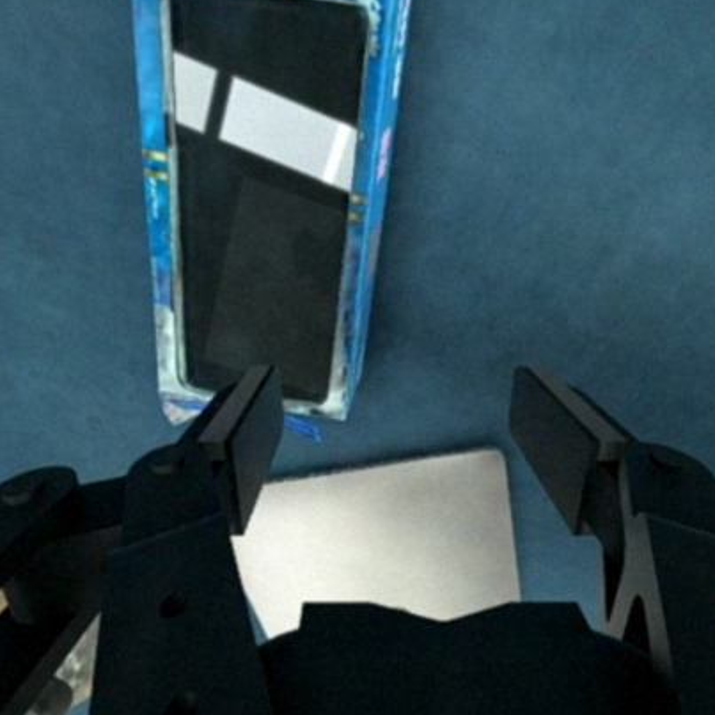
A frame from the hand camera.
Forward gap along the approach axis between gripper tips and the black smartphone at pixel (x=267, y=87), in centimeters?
~6.3 cm

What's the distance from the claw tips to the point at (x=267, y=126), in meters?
~0.112 m

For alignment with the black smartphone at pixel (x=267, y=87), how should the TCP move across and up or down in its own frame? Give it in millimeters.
left by 46 mm; up by 93 mm

